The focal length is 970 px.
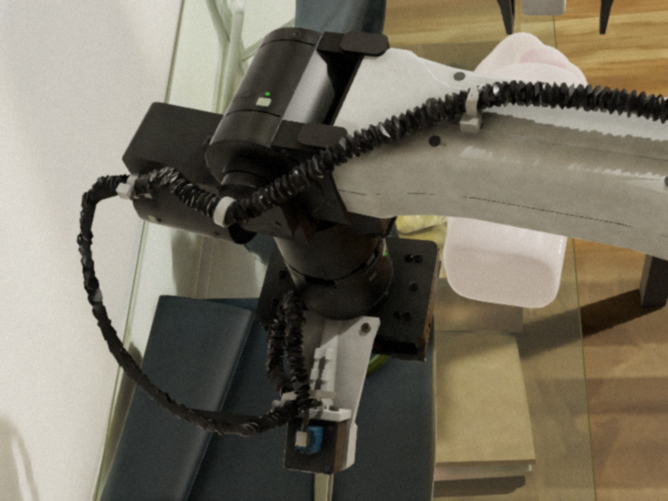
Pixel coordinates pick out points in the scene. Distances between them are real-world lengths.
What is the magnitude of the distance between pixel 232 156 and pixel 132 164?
0.100 metres

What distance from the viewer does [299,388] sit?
1.669ft

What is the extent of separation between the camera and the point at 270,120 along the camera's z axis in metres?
0.415

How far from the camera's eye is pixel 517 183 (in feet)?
1.264

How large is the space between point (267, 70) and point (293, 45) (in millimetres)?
17

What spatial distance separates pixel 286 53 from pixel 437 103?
0.082 metres

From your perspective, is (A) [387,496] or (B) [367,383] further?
(B) [367,383]

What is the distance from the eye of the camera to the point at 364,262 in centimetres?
53.1

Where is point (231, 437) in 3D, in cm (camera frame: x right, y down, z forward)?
(-8.5, 15.5, 80.7)

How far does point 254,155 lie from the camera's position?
417 mm

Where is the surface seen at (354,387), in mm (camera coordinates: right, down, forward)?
(12, 78, 554)

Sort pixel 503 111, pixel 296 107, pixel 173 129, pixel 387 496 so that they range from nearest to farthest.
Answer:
pixel 503 111 < pixel 296 107 < pixel 173 129 < pixel 387 496

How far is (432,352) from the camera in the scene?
80.9 centimetres

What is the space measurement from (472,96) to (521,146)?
2.7 cm

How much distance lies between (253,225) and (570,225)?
142mm

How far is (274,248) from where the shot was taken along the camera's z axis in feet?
1.970

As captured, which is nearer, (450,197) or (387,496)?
(450,197)

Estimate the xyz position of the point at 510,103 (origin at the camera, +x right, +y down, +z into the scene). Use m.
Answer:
(0.071, -0.059, 0.390)

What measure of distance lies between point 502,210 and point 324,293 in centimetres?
15.4

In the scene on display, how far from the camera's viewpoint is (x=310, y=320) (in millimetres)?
565

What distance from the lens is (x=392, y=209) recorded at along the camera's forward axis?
0.426 metres

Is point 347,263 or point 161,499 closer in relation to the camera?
point 347,263

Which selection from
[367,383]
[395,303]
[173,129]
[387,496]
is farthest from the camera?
[367,383]
